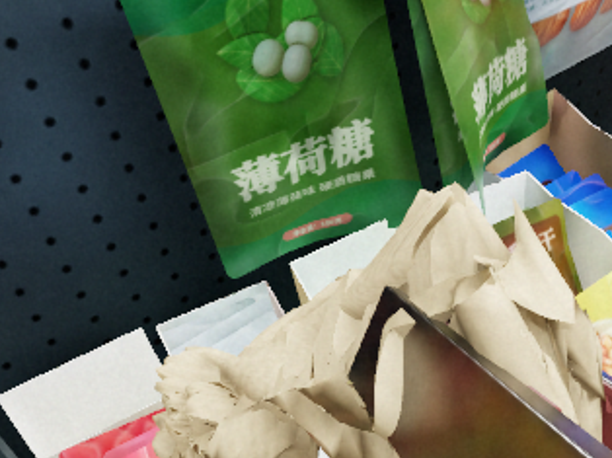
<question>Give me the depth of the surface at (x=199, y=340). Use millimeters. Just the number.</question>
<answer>336</answer>
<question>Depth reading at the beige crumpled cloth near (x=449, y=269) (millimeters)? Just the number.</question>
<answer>113</answer>
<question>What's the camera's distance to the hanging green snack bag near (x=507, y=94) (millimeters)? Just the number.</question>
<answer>356</answer>
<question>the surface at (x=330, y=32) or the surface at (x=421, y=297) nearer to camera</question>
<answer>surface at (x=421, y=297)</answer>
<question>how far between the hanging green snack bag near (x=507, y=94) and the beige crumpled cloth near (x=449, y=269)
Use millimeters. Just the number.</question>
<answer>278</answer>
